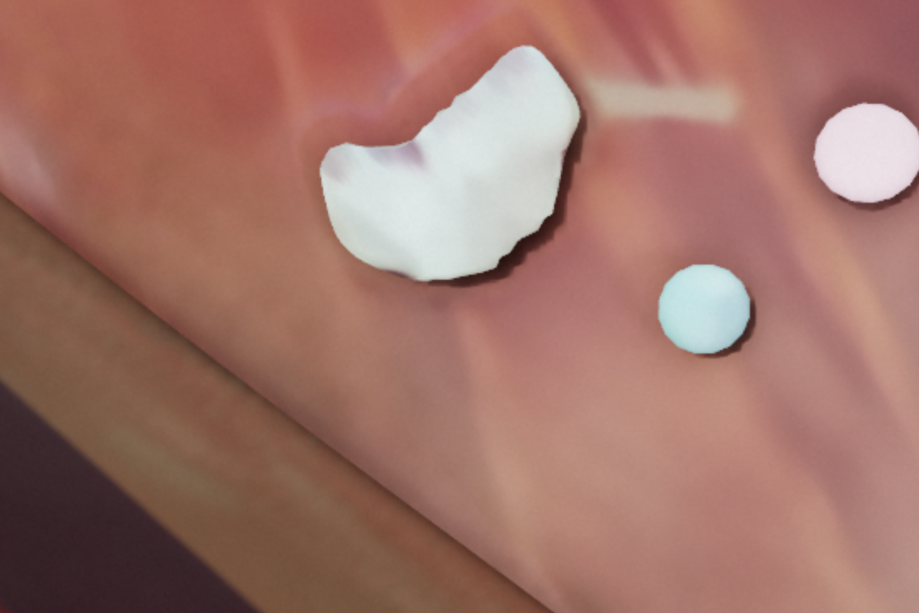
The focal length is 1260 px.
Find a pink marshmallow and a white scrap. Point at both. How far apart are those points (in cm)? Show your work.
Pink marshmallow: at (854, 151), depth ≈ 32.3 cm
White scrap: at (491, 186), depth ≈ 35.6 cm
Offset in the image plane ≈ 9.1 cm
Depth offset = 35.6 − 32.3 = 3.3 cm
Total distance = √(offset in the image plane² + depth offset²) = √(9.1² + 3.3²) = 9.7 cm
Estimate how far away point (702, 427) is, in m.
0.33
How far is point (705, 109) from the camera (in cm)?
35.3
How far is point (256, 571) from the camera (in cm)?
23.0
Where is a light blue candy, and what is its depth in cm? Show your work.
Pixel: (697, 320)
Edge pixels: (659, 309), (749, 309)
Span in pixels = 749 − 659 = 90 px
True span ≈ 2.3 cm
Distance = focal length × true span ÷ span in pixels = 1260 × 2.3 ÷ 90 = 32.2 cm
